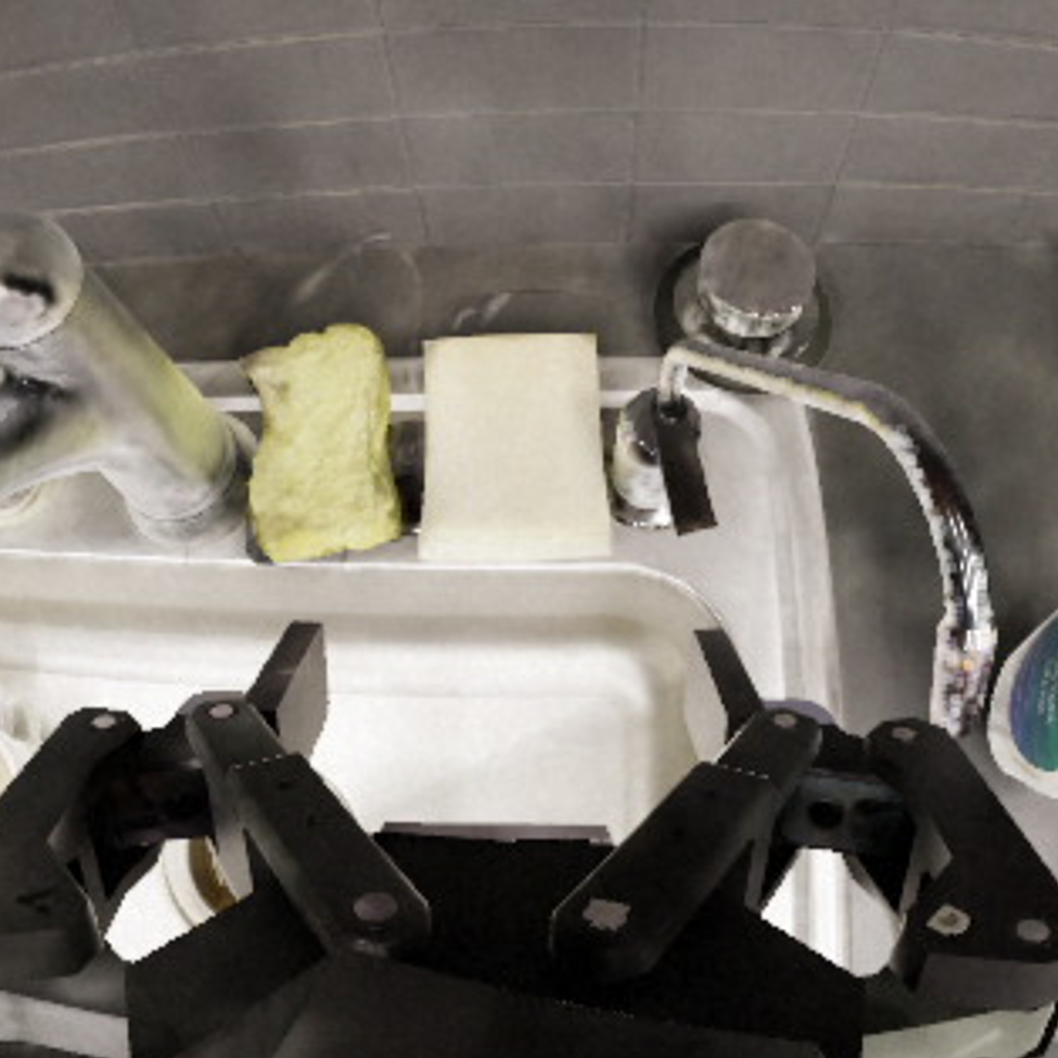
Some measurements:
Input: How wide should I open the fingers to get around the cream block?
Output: 7.0 cm
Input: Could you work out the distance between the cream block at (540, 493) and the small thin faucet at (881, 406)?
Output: 21.0 cm
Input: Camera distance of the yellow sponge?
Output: 39.3 cm
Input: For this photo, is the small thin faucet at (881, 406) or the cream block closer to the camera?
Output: the small thin faucet
